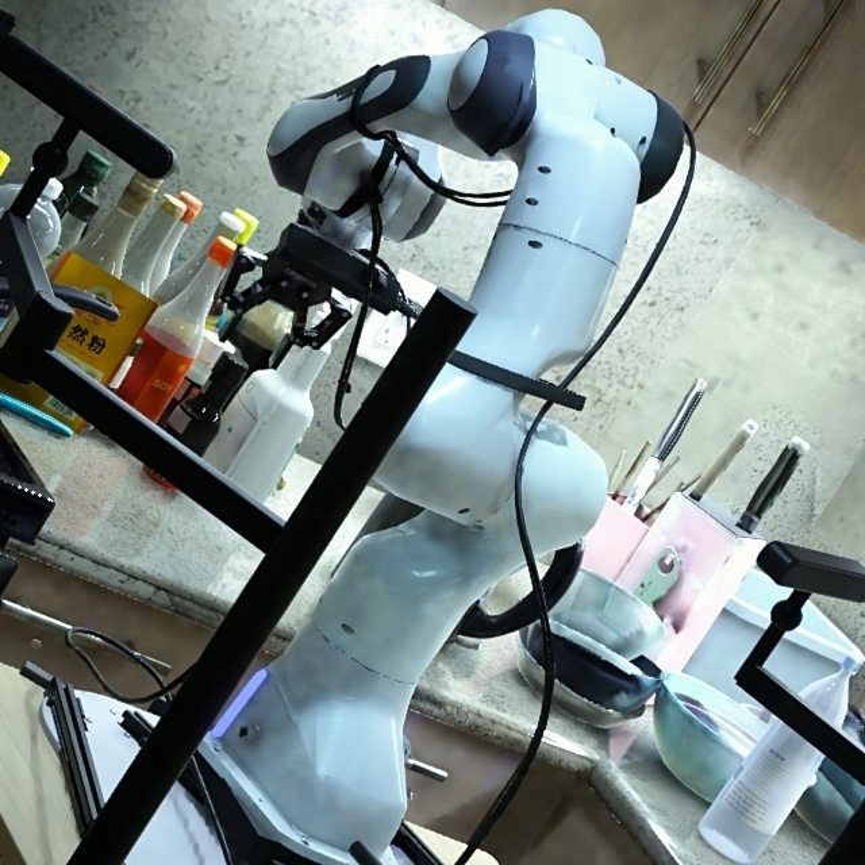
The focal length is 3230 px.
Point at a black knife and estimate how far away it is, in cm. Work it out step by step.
Position in the image: (785, 458)
Edge pixels: (742, 529), (802, 440)
Span in the image = sqrt((802 - 742)^2 + (529 - 440)^2) = 107 px
Real span: about 12.7 cm
Depth = focal length * real span / span in the image = 3230 * 12.7 / 107 = 383.4 cm
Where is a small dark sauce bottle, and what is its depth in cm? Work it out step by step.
Position in the image: (184, 425)
Edge pixels: (184, 400), (221, 425)
Span in the image = sqrt((221 - 184)^2 + (425 - 400)^2) = 45 px
Real span: about 4.7 cm
Depth = focal length * real span / span in the image = 3230 * 4.7 / 45 = 337.4 cm
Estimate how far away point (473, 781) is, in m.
3.47
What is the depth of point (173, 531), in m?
3.30
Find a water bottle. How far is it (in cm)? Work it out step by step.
Position in the image: (727, 818)
Edge pixels: (733, 774), (788, 813)
Span in the image = sqrt((788 - 733)^2 + (813 - 774)^2) = 67 px
Real span: about 7.0 cm
Depth = focal length * real span / span in the image = 3230 * 7.0 / 67 = 337.5 cm
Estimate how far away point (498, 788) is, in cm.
348.7
